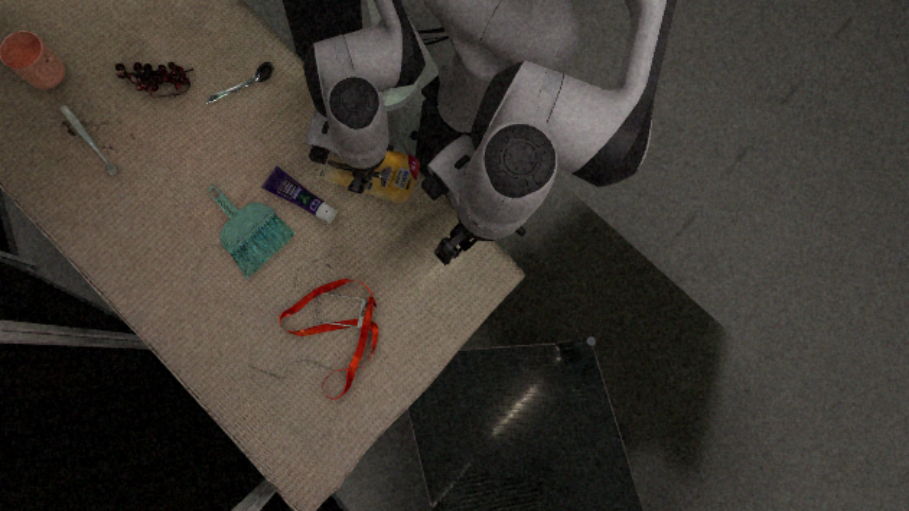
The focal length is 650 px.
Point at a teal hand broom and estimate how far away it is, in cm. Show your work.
Location: (251, 233)
Opposite edges: (220, 240), (261, 203)
Size in the image = √((261 − 220)² + (240 − 203)²) = 55 px
True size ≈ 10.3 cm
Depth = focal length × true size / size in the image = 650 × 10.3 / 55 = 121.7 cm
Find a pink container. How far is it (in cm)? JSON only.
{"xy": [41, 58], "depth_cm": 122.3}
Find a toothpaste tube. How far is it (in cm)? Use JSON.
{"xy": [312, 202], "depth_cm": 123.4}
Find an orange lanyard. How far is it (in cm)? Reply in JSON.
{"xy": [334, 309], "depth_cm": 121.7}
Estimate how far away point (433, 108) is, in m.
1.330
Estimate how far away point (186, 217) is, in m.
1.255
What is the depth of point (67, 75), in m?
1.315
